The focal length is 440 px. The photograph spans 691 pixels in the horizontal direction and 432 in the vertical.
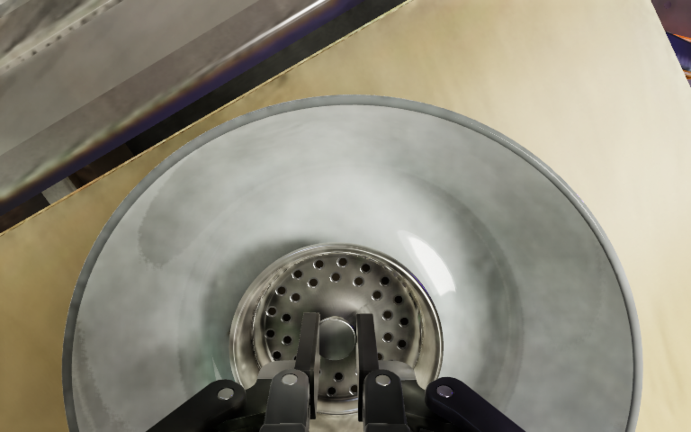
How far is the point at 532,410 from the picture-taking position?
0.18m

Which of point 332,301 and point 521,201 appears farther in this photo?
point 332,301

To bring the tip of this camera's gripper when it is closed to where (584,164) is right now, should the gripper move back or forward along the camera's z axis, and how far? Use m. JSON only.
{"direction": "forward", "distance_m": 0.020}

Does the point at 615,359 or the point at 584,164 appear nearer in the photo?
the point at 615,359

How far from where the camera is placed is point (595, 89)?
200mm

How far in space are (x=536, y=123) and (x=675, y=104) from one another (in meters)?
0.06

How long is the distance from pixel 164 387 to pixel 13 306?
9.6 centimetres

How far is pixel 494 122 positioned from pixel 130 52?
0.558 ft

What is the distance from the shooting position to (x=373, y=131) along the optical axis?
0.500ft

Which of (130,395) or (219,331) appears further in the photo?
(219,331)

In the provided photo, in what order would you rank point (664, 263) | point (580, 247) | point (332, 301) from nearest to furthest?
point (580, 247), point (332, 301), point (664, 263)

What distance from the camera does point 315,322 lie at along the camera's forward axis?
0.567ft

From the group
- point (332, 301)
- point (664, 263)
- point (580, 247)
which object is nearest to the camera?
point (580, 247)

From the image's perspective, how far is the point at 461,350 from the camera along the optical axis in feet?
0.65

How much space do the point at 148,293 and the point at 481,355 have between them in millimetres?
142

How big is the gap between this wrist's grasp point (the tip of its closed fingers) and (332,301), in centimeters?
1.4

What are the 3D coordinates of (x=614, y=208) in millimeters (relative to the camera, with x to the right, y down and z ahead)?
(126, -4, 206)

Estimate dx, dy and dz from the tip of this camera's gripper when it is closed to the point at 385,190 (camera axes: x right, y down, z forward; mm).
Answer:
(20, -61, 4)

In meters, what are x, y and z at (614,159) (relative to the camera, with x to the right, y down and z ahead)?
(0.125, -0.026, 0.203)

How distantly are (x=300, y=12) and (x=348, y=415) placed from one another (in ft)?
0.59

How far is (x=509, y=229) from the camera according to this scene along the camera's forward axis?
17.4 centimetres

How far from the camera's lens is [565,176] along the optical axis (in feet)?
0.67

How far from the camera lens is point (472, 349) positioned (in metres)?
0.20

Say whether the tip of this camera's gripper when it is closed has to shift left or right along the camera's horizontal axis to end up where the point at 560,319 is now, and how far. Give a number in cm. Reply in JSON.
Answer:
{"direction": "right", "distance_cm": 8.5}

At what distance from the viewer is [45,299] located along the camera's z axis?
209 millimetres

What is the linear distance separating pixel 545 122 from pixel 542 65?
26mm

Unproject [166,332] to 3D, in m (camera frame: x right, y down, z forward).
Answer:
(-0.073, 0.047, 0.179)
